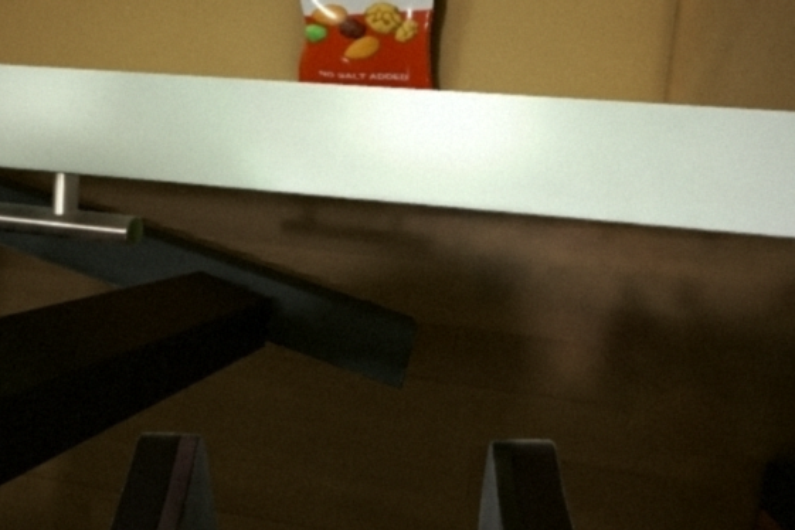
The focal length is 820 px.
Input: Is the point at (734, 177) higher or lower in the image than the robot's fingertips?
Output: Higher.
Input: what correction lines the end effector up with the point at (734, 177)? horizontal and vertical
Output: Right by 58 mm; up by 20 mm.
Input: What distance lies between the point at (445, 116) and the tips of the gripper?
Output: About 66 mm.
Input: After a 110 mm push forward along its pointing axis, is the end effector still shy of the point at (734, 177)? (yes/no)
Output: No.
